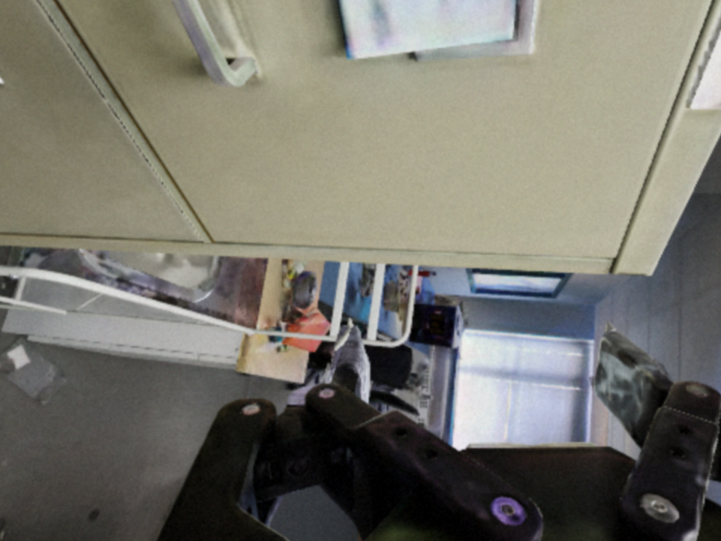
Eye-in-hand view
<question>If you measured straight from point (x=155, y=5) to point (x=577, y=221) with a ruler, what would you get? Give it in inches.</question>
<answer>Approx. 10.0in.</answer>
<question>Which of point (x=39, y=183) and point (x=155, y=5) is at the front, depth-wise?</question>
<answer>Point (x=155, y=5).</answer>
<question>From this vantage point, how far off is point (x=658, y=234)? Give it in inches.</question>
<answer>Approx. 9.7in.</answer>
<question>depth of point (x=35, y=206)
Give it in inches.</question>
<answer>Approx. 15.7in.</answer>
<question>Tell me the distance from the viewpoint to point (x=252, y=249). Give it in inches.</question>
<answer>Approx. 14.2in.</answer>
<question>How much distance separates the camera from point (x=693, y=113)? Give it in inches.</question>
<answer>Approx. 7.7in.</answer>
